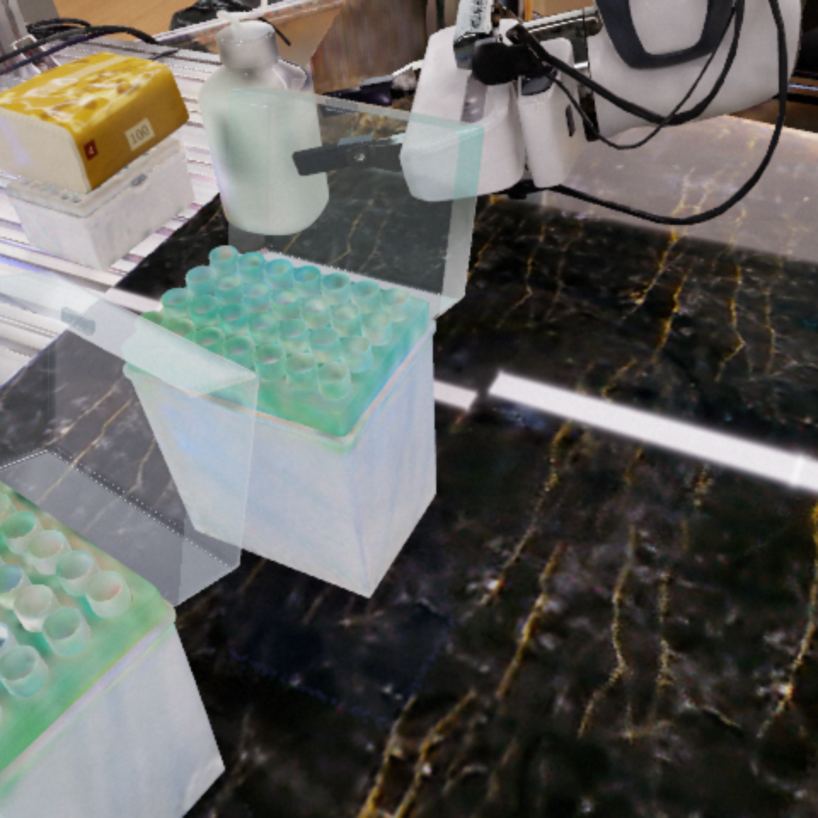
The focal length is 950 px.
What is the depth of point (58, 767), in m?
0.325
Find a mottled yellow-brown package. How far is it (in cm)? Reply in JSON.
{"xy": [144, 103], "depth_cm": 70.6}
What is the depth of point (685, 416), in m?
0.569
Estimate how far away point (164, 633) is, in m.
0.344
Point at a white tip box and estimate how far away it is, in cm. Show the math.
Position in the image: (155, 172)
Endpoints: (22, 226), (192, 190)
Apparent size = √((192 - 22)² + (226 - 190)²) = 174 px
True size ≈ 13.6 cm
Depth = focal length · true size / apparent size = 950 · 13.6 / 174 = 74.3 cm
